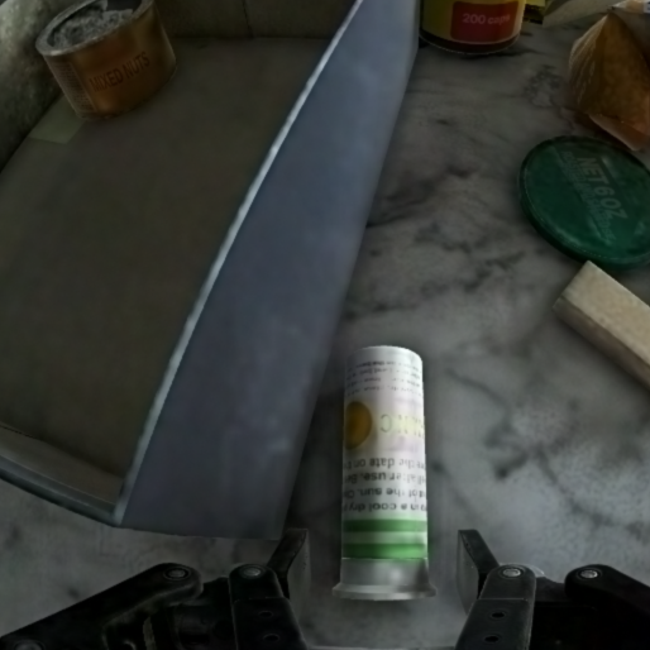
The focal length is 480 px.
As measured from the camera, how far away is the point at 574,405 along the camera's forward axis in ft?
0.582

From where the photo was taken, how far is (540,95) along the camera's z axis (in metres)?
0.258

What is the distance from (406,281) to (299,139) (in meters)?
0.117

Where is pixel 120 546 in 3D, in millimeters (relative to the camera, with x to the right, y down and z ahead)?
(-86, 91, 175)

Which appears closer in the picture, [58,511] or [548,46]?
[58,511]

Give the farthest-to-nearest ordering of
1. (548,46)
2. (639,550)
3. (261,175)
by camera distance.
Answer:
(548,46)
(639,550)
(261,175)

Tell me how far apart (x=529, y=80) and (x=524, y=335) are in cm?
18.4

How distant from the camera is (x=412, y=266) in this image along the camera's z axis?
0.214 meters

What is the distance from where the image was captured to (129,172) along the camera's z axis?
0.852 feet

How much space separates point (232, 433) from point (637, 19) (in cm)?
26.9

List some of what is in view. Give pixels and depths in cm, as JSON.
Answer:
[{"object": "green lid", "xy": [574, 192], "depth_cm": 21.5}, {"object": "white tube", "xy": [387, 376], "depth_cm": 16.3}]

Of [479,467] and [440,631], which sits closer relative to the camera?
[440,631]

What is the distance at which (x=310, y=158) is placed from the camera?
4.56 inches

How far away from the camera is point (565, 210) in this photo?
0.211 meters

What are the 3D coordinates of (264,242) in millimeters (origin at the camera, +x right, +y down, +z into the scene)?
(-13, -17, 101)

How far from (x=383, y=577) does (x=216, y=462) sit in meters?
0.070

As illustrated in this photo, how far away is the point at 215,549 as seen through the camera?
0.171m

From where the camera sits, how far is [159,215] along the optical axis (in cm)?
24.2
